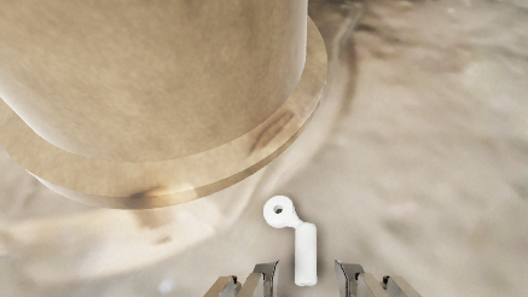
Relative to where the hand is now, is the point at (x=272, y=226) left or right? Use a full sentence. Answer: With respect to the fingers, the point at (x=272, y=226) is located on the left.
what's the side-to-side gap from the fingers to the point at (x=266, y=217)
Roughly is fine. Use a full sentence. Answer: Relative to the jaws, the side-to-side position of the point at (x=266, y=217) is 3 cm to the left.
